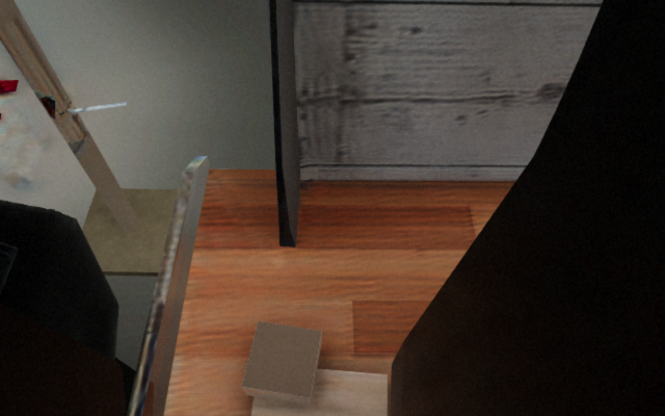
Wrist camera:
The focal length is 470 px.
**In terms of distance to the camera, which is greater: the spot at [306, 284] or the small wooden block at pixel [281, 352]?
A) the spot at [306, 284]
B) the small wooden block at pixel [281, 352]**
A) the spot at [306, 284]

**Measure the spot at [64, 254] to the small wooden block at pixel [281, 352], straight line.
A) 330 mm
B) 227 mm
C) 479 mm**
A) 330 mm

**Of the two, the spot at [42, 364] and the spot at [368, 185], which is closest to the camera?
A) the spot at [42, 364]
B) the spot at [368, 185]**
A) the spot at [42, 364]

